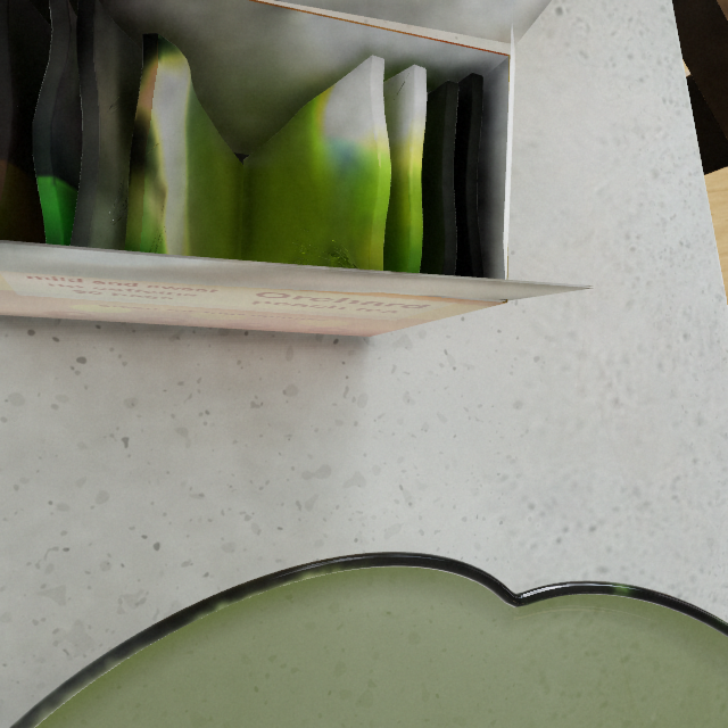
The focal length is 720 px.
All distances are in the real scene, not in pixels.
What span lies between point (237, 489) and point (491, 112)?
16.0cm

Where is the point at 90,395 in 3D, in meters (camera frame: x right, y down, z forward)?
(-0.097, 0.011, 0.254)

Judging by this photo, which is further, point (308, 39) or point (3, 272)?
point (308, 39)

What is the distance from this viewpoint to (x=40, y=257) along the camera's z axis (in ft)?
0.42

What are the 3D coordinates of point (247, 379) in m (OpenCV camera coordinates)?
(-0.044, 0.006, 0.273)

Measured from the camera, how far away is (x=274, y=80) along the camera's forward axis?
0.696 ft

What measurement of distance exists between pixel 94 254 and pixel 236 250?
5.64 inches

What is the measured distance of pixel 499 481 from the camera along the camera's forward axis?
12.14 inches

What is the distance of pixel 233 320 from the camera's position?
0.801 feet

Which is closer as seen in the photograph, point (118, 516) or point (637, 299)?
point (118, 516)

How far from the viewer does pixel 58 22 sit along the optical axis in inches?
6.38

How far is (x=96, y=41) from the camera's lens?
0.546 feet

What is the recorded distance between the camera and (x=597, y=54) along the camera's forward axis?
33.7 cm

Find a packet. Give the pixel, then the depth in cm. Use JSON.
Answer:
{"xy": [185, 215], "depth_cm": 21.7}

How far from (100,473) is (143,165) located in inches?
4.92

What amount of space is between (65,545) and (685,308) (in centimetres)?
29.2

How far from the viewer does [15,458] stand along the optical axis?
245 millimetres

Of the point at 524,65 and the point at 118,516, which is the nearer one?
the point at 118,516
